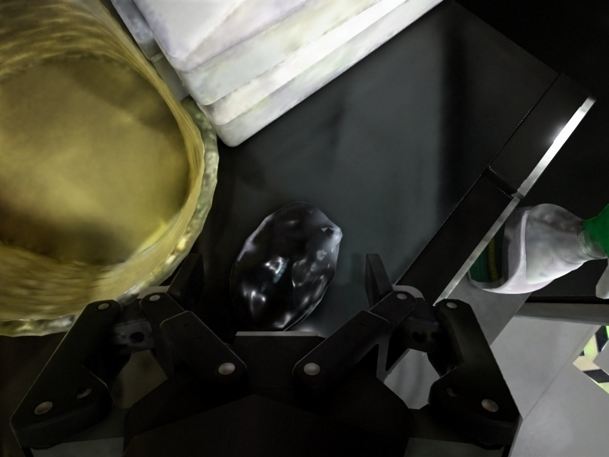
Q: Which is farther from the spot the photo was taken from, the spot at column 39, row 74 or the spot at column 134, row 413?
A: The spot at column 39, row 74.
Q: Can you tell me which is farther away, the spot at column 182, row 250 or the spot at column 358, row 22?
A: It would be the spot at column 358, row 22.
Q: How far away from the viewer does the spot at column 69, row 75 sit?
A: It's about 26.7 cm away.
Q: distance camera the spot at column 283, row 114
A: Close to 26.8 cm.
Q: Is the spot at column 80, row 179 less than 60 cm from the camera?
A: yes
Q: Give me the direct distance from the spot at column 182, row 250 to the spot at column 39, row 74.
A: roughly 19.2 cm
